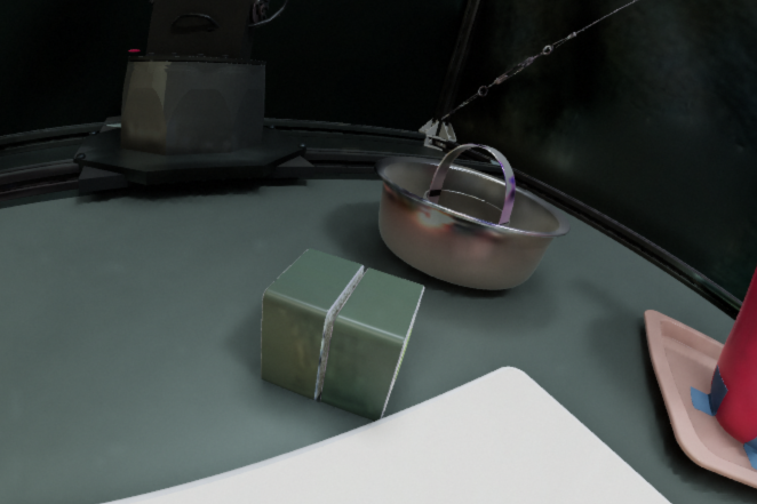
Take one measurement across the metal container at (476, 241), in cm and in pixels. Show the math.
Real size ≈ 9.4 cm
Edge pixels: (380, 200), (544, 254)
Apparent size = √((544 − 380)² + (254 − 200)²) = 173 px
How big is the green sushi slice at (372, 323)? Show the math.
Real size ≈ 4.8 cm
Edge pixels: (344, 410), (389, 274)
Apparent size = √((389 − 344)² + (410 − 274)²) = 143 px
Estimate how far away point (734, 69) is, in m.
0.274
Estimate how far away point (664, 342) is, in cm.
21.9
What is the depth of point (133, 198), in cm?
21.4
